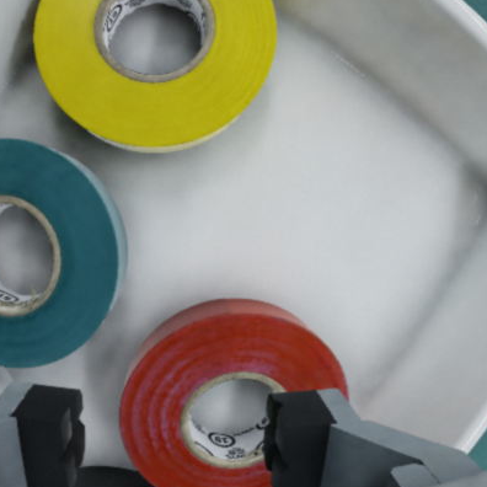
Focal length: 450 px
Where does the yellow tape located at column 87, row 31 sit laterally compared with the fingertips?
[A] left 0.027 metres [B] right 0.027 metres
A
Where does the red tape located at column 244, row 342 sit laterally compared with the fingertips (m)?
right 0.020 metres
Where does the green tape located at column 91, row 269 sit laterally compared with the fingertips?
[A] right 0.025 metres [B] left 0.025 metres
B
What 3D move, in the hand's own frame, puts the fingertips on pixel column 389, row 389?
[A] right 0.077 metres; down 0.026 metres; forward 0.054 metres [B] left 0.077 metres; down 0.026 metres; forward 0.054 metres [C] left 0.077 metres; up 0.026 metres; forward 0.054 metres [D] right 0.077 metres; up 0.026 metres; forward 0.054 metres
A
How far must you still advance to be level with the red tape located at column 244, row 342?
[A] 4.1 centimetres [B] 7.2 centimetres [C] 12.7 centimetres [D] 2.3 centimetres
A
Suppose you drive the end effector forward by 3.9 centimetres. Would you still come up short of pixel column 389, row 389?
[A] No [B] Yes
B
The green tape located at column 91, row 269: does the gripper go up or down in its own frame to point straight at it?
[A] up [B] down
A
